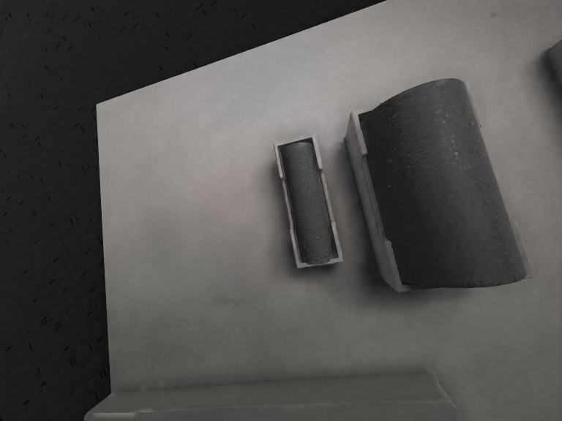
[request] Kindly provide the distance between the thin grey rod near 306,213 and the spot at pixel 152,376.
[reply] About 11.4 centimetres.
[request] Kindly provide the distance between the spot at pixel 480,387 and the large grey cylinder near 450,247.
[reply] About 6.7 centimetres.
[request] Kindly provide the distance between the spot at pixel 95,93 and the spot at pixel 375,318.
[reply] About 21.9 centimetres.
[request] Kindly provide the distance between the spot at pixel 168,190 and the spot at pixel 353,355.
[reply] About 12.0 centimetres.
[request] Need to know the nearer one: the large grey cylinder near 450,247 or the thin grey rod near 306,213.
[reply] The large grey cylinder is in front.
